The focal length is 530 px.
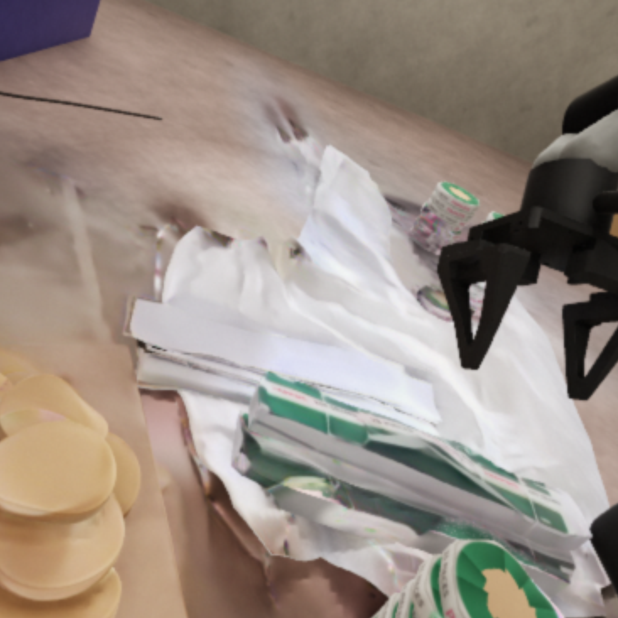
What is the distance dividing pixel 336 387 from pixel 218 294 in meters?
0.190

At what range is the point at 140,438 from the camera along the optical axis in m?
0.450

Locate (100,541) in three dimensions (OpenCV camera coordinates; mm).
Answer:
(-142, 160, 329)

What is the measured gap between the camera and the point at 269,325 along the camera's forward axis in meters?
0.681

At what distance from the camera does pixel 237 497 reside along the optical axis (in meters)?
0.408

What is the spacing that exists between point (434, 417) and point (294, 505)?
277 mm

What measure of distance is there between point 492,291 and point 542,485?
13.32 inches

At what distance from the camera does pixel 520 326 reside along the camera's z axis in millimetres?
1066

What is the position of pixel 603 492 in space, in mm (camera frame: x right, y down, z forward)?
(380, 248, 711)

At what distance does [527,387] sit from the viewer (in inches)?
34.03

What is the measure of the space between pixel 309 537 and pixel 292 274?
0.432 m

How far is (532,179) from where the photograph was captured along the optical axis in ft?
1.293

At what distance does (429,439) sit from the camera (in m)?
0.522

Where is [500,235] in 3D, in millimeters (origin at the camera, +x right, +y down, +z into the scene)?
(128, -45, 388)

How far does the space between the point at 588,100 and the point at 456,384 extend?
44.1cm

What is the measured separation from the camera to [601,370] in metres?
0.380

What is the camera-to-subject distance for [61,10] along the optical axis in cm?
121.1
